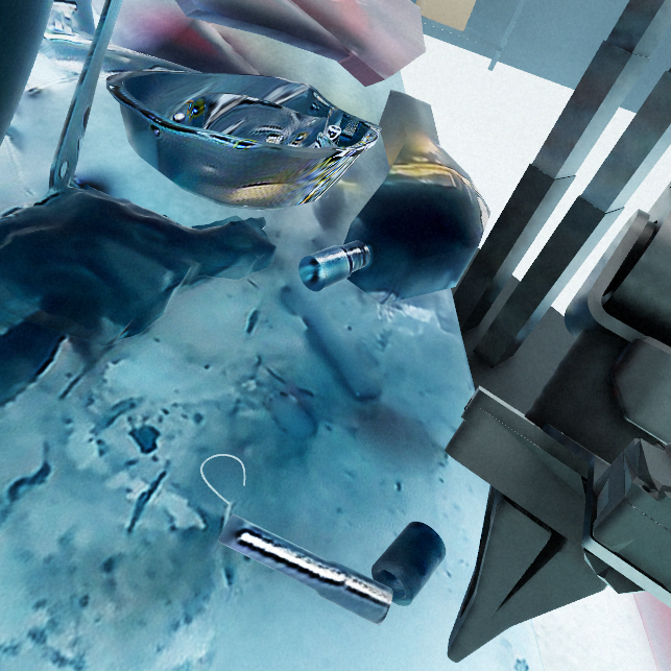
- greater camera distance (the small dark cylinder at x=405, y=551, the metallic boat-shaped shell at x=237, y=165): The metallic boat-shaped shell
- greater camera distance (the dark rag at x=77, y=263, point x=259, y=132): Point x=259, y=132
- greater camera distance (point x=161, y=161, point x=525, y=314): Point x=525, y=314
